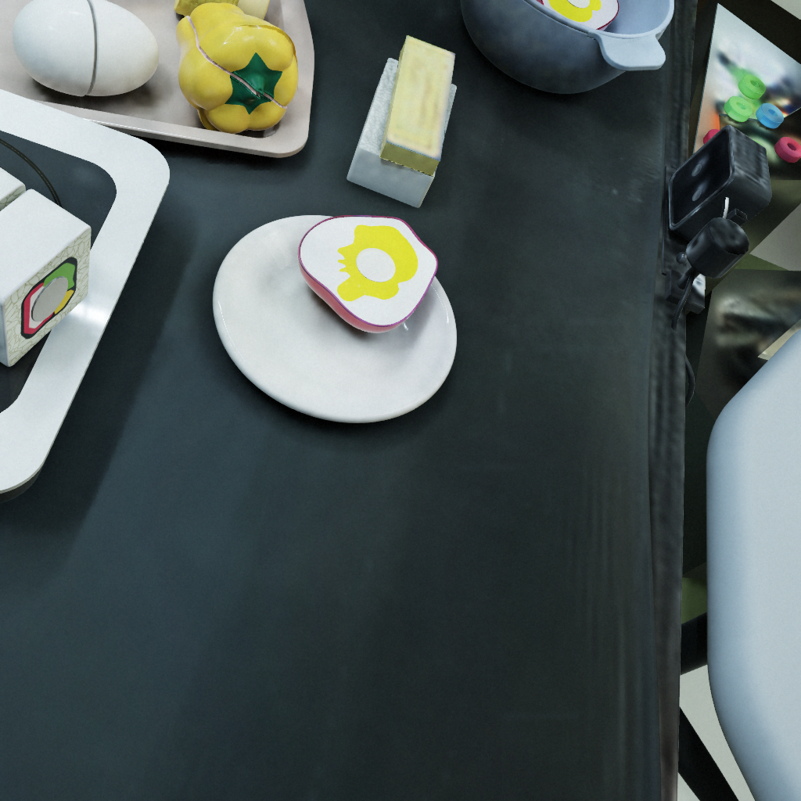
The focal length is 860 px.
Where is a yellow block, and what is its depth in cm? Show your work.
Position in the image: (411, 94)
Edges: (391, 99), (447, 110)
Size in pixels = sqrt((447 - 391)^2 + (110 - 99)^2) = 57 px
Physical size: about 2.6 cm
Depth = focal length * physical size / size in pixels = 860 * 2.6 / 57 = 39.2 cm
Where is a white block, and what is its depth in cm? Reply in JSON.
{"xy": [366, 152], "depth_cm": 38.4}
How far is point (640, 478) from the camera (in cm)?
36.7
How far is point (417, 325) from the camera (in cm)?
36.2
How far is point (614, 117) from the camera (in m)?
0.496
